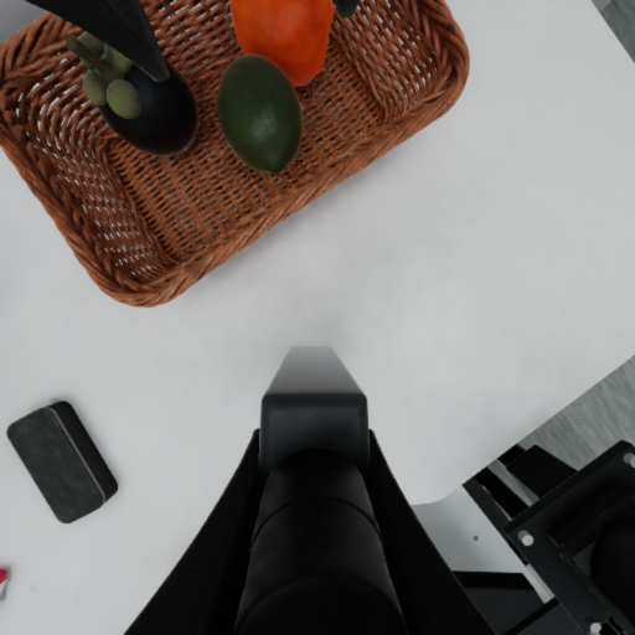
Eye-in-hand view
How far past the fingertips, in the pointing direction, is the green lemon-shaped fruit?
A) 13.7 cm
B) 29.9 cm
A) 13.7 cm

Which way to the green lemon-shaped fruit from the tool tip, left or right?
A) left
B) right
A) left

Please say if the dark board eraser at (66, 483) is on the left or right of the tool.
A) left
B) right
A) left

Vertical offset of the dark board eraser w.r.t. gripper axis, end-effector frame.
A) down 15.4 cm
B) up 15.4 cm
A) down 15.4 cm

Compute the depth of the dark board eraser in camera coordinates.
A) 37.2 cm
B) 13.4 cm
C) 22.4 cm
C) 22.4 cm

